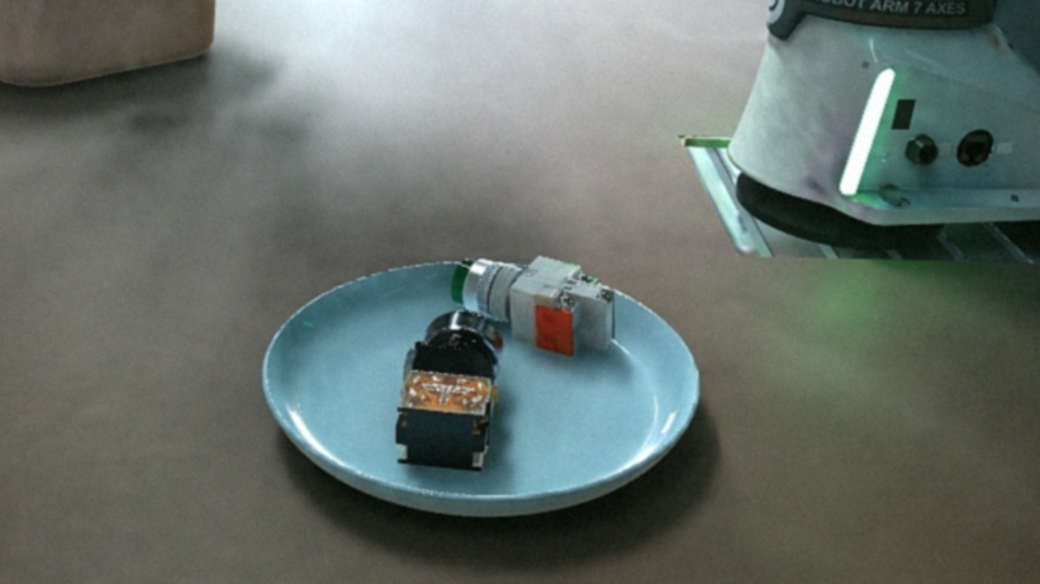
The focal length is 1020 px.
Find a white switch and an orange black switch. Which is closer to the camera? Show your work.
White switch: at (566, 318), depth ≈ 46.1 cm
Orange black switch: at (437, 371), depth ≈ 40.4 cm
Comparison: 40.4 < 46.1
Answer: orange black switch
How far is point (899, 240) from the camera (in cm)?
61.4
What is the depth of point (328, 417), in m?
0.421
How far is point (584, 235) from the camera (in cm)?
60.3
